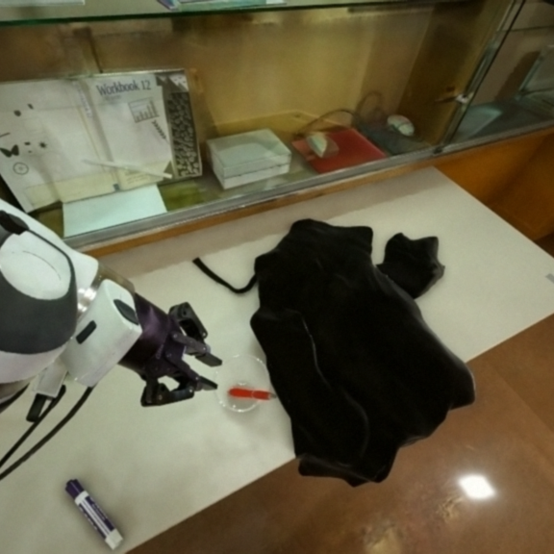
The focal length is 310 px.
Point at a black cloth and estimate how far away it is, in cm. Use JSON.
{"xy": [360, 332], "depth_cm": 63.7}
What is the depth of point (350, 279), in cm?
72.1
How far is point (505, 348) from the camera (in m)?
1.540
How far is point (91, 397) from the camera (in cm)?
56.9
